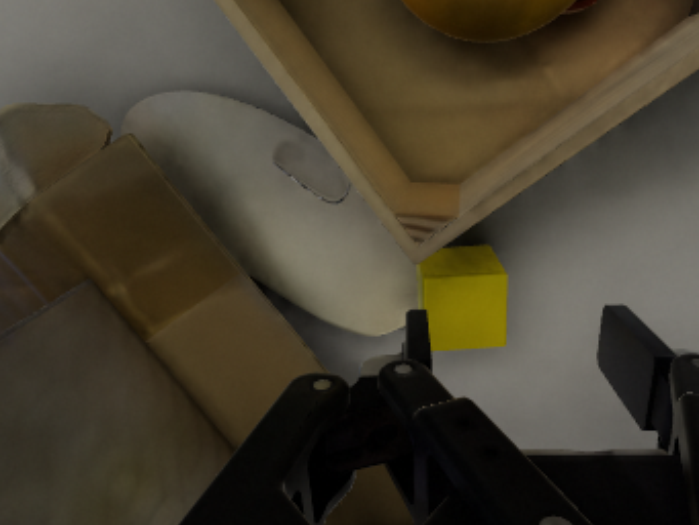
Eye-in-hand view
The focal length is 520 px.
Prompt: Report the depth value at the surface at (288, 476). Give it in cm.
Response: Roughly 9.2 cm.

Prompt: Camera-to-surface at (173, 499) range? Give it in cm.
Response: 16.4 cm from the camera.

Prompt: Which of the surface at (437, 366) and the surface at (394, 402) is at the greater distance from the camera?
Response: The surface at (437, 366) sits farther back.

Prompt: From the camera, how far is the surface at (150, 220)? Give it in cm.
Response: Roughly 18.6 cm from the viewpoint.

